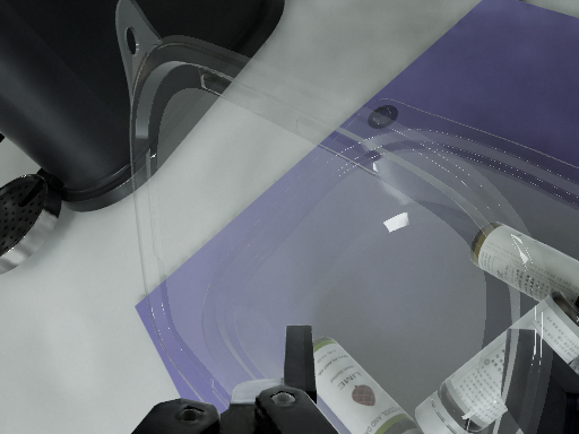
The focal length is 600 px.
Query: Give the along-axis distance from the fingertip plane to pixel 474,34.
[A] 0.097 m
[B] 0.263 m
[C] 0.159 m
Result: B
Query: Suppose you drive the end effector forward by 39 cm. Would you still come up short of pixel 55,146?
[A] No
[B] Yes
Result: A
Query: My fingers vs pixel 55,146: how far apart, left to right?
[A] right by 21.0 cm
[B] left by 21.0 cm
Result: B
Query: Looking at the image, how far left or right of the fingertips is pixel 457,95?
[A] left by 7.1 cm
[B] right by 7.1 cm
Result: B
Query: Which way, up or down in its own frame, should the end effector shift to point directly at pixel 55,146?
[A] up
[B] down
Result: A
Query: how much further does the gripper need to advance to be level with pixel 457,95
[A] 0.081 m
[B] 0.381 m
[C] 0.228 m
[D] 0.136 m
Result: C
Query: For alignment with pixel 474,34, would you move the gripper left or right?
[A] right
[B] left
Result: A
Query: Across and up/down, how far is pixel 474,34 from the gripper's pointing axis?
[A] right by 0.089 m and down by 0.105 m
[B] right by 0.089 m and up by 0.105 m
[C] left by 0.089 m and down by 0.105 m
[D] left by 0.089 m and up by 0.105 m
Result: B
